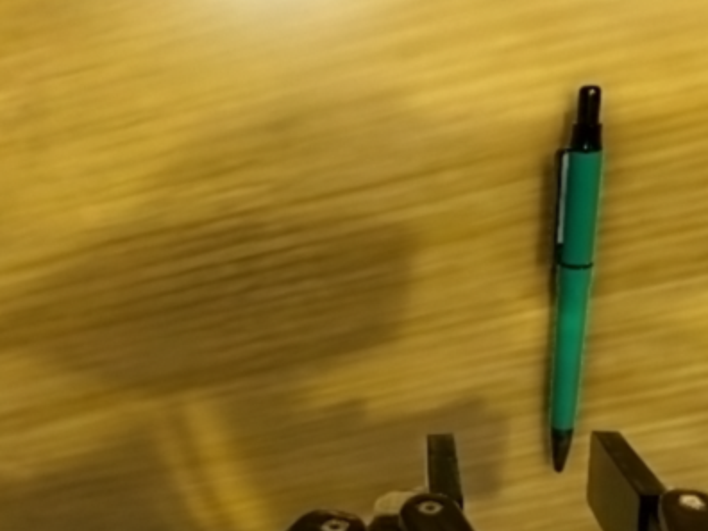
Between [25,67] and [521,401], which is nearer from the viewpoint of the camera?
[25,67]

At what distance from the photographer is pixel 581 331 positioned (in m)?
0.210

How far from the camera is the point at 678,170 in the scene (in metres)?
0.202

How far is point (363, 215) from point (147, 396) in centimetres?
10.5

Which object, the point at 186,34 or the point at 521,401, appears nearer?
the point at 186,34

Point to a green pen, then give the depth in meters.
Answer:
(576, 265), 0.202 meters

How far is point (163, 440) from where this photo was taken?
0.804 ft

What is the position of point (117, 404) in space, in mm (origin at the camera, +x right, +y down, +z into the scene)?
(-87, 53, 242)

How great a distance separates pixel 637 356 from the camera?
0.729 ft

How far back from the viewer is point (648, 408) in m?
0.228

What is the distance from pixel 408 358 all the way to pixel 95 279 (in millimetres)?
110

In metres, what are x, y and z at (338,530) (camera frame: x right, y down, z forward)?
(-0.003, 0.048, 0.110)

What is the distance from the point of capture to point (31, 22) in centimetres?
20.4

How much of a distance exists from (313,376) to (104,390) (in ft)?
0.251

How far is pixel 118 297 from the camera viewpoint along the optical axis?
22.8cm

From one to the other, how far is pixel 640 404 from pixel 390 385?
9.7 centimetres

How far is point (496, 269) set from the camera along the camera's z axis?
8.51 inches
